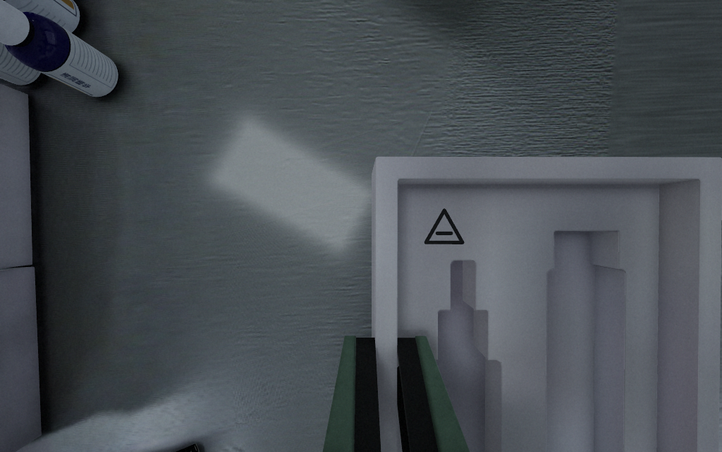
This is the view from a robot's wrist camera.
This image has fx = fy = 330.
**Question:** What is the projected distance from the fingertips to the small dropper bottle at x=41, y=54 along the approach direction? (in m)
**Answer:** 0.130m

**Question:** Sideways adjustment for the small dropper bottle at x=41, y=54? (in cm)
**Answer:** left by 20.5cm

